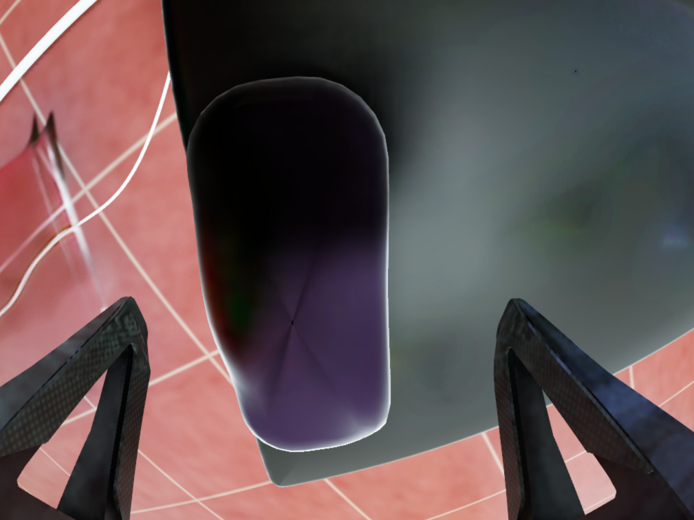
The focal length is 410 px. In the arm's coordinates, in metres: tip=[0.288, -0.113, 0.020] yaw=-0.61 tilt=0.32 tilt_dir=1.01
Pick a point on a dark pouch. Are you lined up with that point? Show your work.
Dark pouch: at (269, 202)
Going straight down, the gripper lands at: (324, 236)
Offset right in the picture ≈ -0.021 m
Offset up in the picture ≈ 0.014 m
Picture right, in the arm's axes = (cos(yaw), sin(yaw)) = (cos(-0.61), sin(-0.61)) = (0.820, -0.573)
Picture up, in the arm's axes = (-sin(yaw), cos(yaw)) = (0.573, 0.820)
Move = offset right × picture right + offset up × picture up = -0.021 × (0.820, -0.573) + 0.014 × (0.573, 0.820) = (-0.009, 0.024) m
New position = tip + move = (0.288, -0.113) + (-0.009, 0.024) = (0.279, -0.089) m
Distance to move = √((-0.009)² + 0.024²) = 0.026 m
Lined up (within 0.02 m)? 0.026 ≥ 0.02, so no
